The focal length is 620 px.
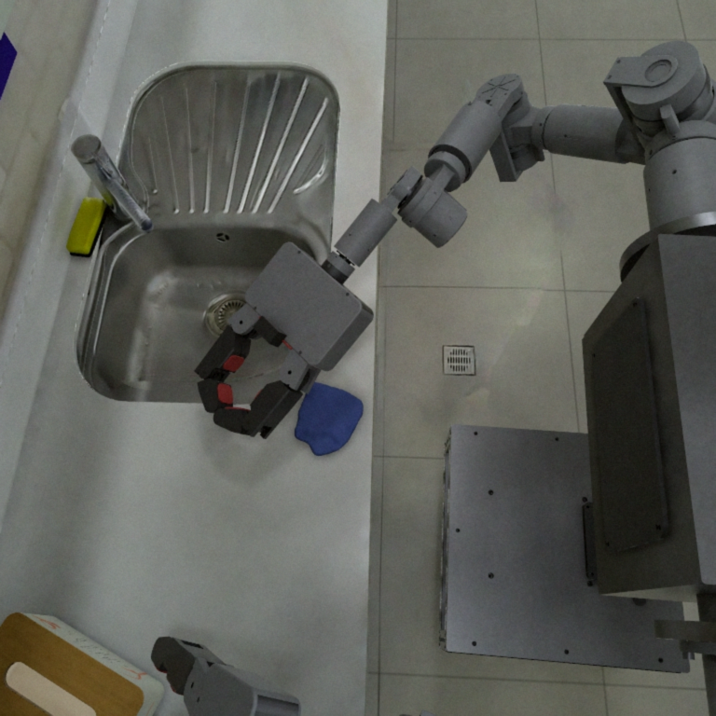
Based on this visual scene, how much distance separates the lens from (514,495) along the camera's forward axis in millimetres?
1459

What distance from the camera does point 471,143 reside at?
897 millimetres

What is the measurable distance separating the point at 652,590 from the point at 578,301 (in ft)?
5.442

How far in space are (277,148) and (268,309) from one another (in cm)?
51.1

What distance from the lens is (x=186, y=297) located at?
1304mm

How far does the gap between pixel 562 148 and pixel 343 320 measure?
1.409 feet

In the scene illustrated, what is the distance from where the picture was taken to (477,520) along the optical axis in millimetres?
1439

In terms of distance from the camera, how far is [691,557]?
48.8 centimetres

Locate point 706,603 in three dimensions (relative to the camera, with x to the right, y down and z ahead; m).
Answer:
(0.308, 0.217, 0.545)

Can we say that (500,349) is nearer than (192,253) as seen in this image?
No

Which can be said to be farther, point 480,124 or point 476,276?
point 476,276

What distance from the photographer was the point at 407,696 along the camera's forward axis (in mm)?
1658

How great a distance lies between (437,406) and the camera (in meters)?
1.974

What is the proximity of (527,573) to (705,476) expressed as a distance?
97.7cm

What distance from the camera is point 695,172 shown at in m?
0.680

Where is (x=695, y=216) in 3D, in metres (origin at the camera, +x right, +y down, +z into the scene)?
(0.341, -0.143, 0.622)

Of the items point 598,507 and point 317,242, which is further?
point 317,242

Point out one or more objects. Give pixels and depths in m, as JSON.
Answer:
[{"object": "yellow sponge", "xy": [89, 226], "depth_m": 1.152}, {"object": "chrome tap spout", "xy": [127, 199], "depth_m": 1.044}, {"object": "blue cloth", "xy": [337, 406], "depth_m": 1.012}]
